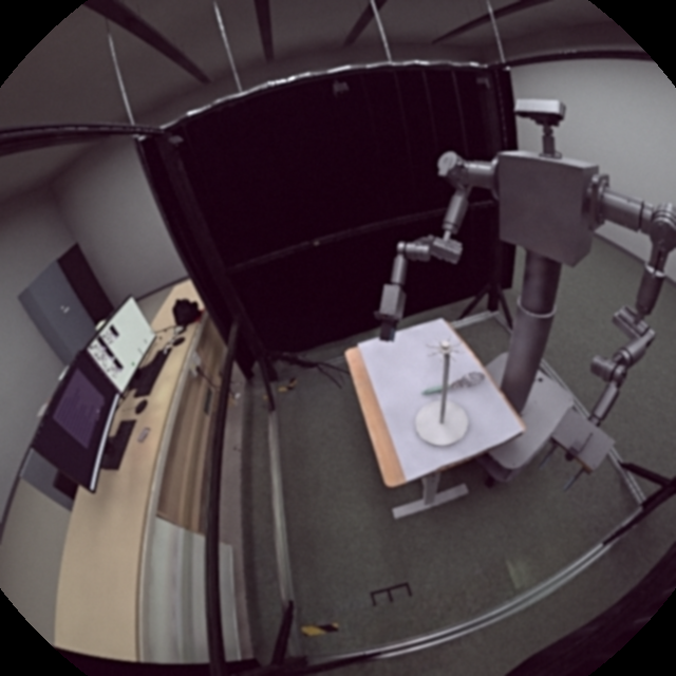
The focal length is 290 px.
Operator: Length of the straight line joining the spot at pixel (323, 137) and the white stand near (448, 426)?
Robot: 5.9ft
Operator: Checking: how far is the spot at pixel (244, 428) from my camera right now?
Robot: 6.8ft
Operator: Is the white stand near (448, 426) nearer than 8.2ft to the camera or not? (Y/N)
Robot: Y
Operator: Which object, the spot at pixel (241, 575) or the spot at pixel (354, 152), has more distance to the camera?
Robot: The spot at pixel (354, 152)
Operator: How much farther from the camera is the spot at pixel (337, 392) than the spot at pixel (323, 137)?
Robot: 2.0ft
